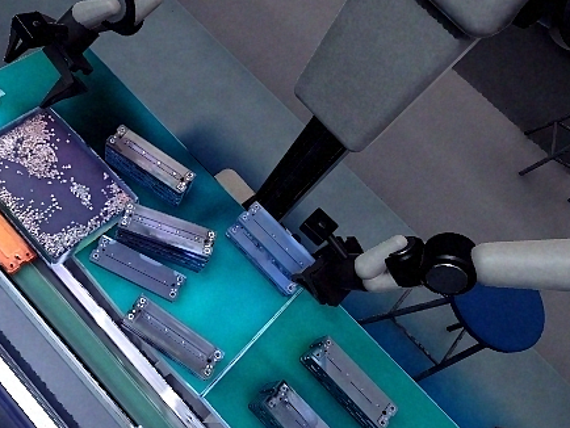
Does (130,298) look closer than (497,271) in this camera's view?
No

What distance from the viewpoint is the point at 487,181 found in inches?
93.69

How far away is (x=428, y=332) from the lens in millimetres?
1882

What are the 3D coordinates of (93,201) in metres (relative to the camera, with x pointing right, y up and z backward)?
(-0.349, 0.023, -0.779)

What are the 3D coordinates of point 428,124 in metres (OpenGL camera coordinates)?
(0.670, 0.431, -2.400)

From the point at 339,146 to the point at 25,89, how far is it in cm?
64.2

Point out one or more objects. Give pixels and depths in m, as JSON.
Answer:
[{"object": "stool", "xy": [494, 311], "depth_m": 1.445}, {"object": "parts tray", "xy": [16, 183], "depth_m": 0.735}]

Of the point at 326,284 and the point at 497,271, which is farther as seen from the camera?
the point at 326,284

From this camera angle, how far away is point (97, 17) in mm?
633

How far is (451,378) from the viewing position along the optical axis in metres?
1.833

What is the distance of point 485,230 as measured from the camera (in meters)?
2.236

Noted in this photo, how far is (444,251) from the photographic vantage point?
60.2 cm

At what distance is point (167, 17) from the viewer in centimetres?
205.1

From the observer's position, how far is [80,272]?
3.011ft

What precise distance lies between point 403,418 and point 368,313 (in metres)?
0.959

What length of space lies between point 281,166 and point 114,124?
427mm

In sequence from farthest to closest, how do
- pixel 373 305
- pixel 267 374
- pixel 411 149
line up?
pixel 411 149 > pixel 373 305 > pixel 267 374

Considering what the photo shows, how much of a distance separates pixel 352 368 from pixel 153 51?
64.83 inches
